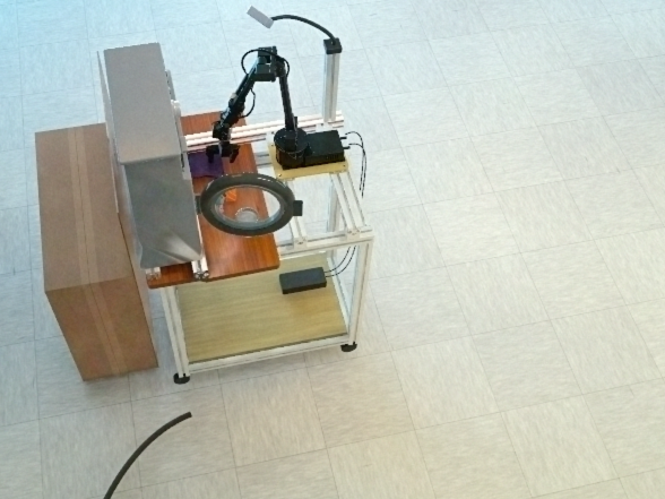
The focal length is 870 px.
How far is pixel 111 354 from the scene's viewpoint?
2.879 metres

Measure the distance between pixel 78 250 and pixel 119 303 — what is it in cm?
20.3

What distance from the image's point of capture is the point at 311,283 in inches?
120.13

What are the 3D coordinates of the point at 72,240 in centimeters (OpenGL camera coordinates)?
(-78.0, 2.7, -260.7)

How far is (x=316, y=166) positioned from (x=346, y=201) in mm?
140

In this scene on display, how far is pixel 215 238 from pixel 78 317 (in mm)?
544

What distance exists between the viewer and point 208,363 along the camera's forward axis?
2911mm

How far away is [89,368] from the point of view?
291.8 cm

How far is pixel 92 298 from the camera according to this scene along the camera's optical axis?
258.5cm

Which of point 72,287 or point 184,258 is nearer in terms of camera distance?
point 184,258

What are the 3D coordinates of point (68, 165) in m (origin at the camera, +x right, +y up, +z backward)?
(-0.843, 0.267, -2.769)

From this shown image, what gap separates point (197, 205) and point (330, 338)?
3.012 feet

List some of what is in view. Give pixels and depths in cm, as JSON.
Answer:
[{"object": "grey washing machine", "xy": [147, 104], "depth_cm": 207.1}, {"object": "washing machine door", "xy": [266, 198], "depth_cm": 222.8}]

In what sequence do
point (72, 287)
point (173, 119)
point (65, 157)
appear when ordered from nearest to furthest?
1. point (173, 119)
2. point (72, 287)
3. point (65, 157)

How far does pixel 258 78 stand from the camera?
224.1 centimetres

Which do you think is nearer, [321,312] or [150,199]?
[150,199]

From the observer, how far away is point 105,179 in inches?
108.06

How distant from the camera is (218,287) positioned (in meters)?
3.067
